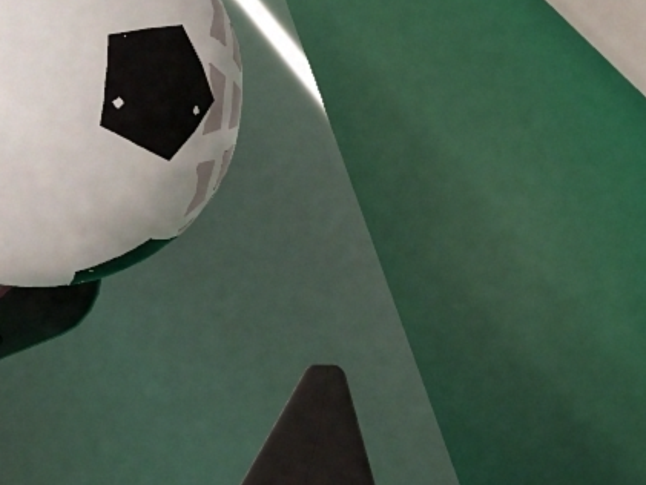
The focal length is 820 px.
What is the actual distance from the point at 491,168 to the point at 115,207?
0.13m

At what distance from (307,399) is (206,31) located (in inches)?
2.29

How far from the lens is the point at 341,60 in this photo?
0.25 meters

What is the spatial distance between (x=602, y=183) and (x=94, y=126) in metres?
0.15

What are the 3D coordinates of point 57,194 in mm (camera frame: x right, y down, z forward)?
(-36, -7, 114)

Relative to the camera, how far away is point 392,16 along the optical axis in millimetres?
247

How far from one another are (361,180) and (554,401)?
83 millimetres

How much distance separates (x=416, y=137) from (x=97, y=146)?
13.8cm

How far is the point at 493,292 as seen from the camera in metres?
0.22

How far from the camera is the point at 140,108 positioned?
0.375 ft

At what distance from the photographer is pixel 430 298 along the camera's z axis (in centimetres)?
22.6

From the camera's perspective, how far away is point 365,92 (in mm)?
246

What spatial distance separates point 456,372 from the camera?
0.22m

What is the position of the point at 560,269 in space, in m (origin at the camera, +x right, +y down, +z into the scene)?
(0.063, 0.007, 0.213)

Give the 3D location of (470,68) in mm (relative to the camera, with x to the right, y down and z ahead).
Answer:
(43, -51, 234)

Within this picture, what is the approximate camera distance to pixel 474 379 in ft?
0.71

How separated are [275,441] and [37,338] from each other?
0.323 feet

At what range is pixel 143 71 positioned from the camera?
11.4 centimetres
